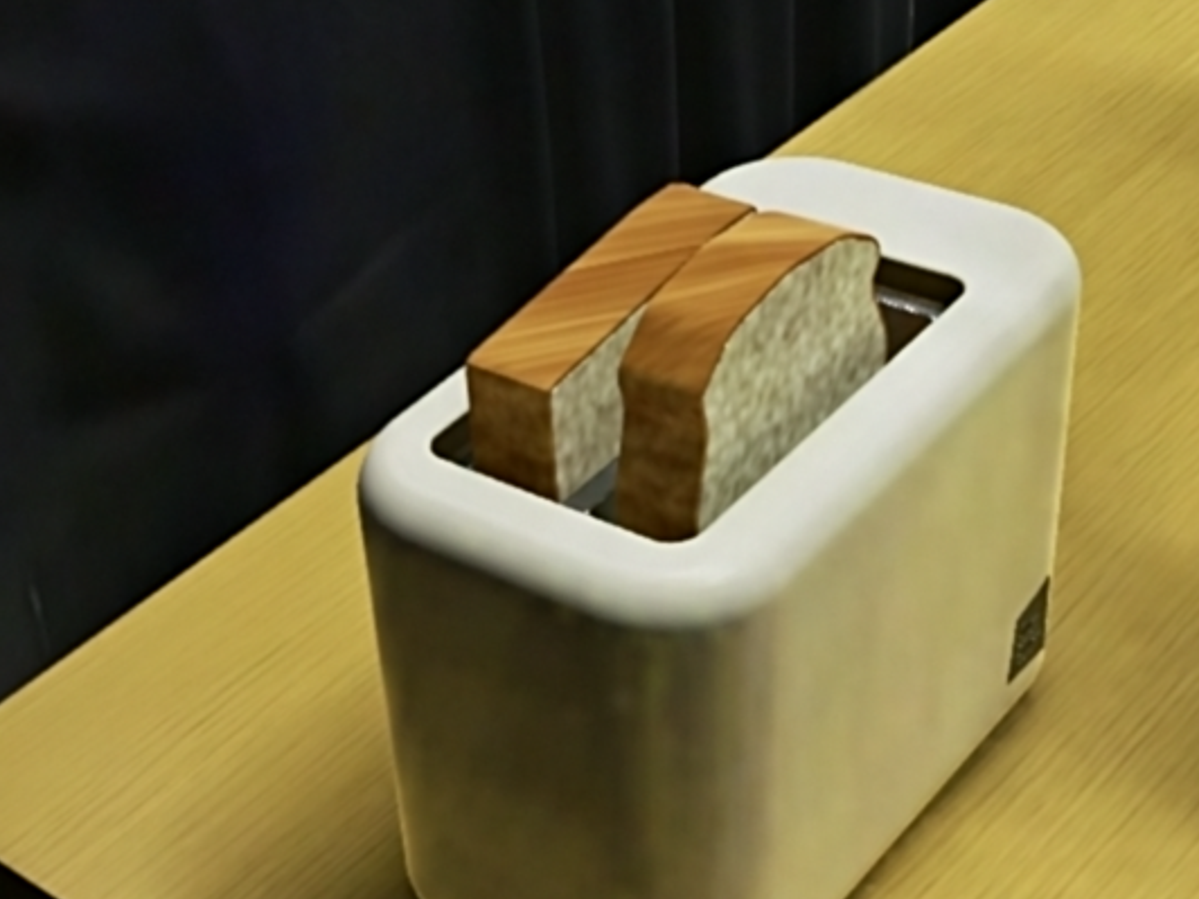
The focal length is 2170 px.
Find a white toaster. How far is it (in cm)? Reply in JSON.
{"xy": [724, 776], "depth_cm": 56.5}
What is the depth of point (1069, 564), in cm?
77.9
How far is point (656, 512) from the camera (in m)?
0.562
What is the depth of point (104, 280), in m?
1.164
